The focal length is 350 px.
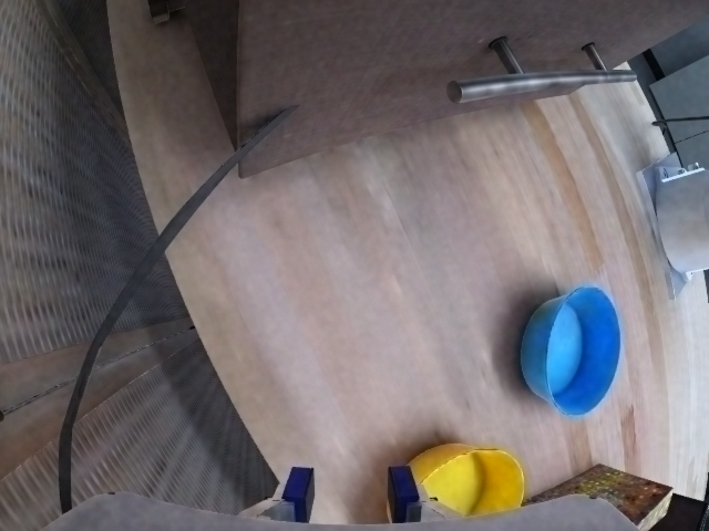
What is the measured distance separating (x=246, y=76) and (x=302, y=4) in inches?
1.25

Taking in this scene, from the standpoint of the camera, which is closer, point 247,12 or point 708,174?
point 247,12

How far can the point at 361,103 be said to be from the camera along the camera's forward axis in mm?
157

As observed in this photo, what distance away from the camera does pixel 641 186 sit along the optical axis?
0.38 m

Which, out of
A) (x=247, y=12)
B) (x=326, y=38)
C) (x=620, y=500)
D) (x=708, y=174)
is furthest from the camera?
(x=708, y=174)

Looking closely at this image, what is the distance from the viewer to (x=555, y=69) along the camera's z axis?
196 millimetres

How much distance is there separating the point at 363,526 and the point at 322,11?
0.16 m

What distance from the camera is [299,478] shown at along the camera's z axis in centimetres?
15.1

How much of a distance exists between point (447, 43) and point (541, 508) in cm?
18.5

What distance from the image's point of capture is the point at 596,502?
89mm

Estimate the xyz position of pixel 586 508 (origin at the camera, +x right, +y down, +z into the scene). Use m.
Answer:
(0.085, 0.089, 0.088)

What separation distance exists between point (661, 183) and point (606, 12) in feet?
1.36

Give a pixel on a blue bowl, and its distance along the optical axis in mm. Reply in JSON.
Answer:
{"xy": [563, 341], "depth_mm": 302}

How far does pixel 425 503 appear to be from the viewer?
0.418 ft

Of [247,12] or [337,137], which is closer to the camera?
[247,12]

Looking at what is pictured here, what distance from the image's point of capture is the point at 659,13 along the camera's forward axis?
120 millimetres

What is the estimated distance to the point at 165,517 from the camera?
0.297 feet

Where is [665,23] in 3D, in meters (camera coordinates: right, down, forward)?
(0.218, -0.170, 0.136)
